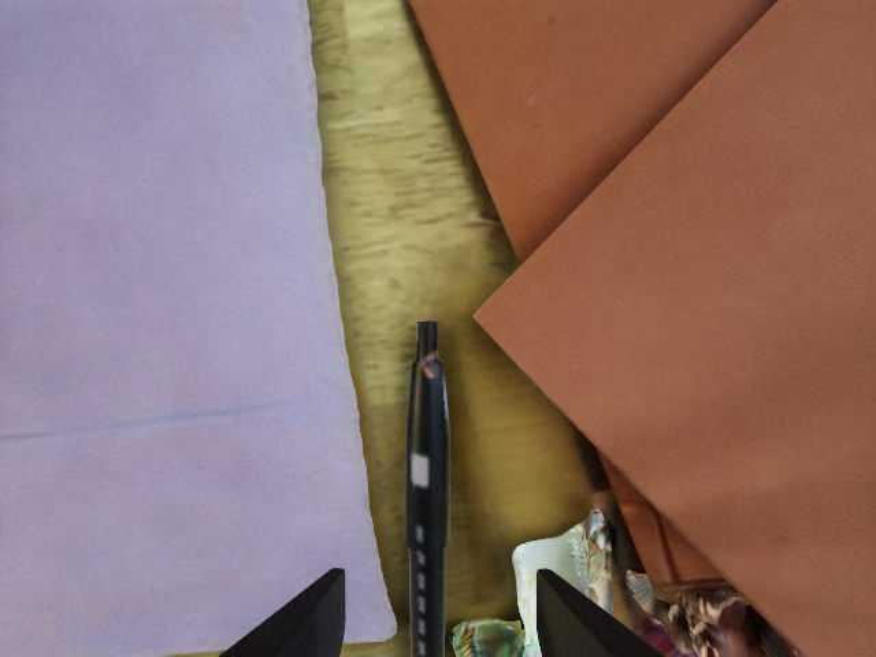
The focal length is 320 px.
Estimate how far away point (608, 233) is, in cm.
6.9
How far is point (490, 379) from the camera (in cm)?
9.5
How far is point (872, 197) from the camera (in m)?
0.06
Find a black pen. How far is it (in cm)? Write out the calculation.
Location: (420, 489)
Edges: (405, 488), (450, 488)
Span in the image = 450 - 405 = 45 px
Real span ≈ 1.2 cm
Depth = focal length * real span / span in the image = 320 * 1.2 / 45 = 8.5 cm
